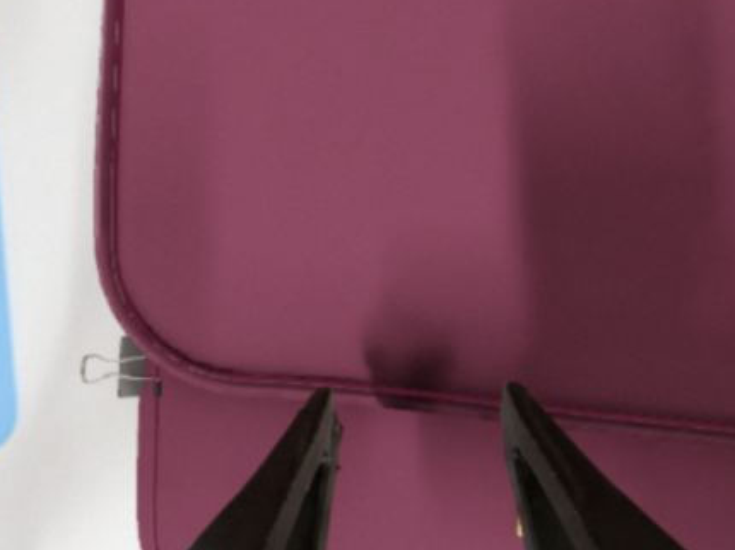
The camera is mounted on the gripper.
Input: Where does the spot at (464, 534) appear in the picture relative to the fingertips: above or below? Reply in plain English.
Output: The spot at (464, 534) appears below the fingertips in the picture.
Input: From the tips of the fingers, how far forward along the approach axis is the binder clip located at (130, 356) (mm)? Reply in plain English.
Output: Projected onto the approach axis, the distance from the fingertips to the binder clip located at (130, 356) comes to 43 mm.
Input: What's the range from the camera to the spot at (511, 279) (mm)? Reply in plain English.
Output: The camera is separated from the spot at (511, 279) by 108 mm.
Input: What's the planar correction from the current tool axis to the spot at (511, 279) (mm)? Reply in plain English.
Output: Aligning the claw with the spot at (511, 279) in the gripper frame takes 29 mm right and 22 mm up.
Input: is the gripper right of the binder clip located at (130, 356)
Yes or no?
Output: Yes.
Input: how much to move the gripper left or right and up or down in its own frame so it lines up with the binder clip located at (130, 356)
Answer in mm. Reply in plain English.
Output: To line the gripper up with the binder clip located at (130, 356) in its own frame, it should move 117 mm left and 30 mm down.
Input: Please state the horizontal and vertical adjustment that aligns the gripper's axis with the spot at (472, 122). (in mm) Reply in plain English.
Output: For a straight-on approach to the spot at (472, 122), shift the end effector 15 mm right and 64 mm up.
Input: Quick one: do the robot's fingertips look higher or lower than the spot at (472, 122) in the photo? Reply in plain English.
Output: The robot's fingertips are lower in the photo.
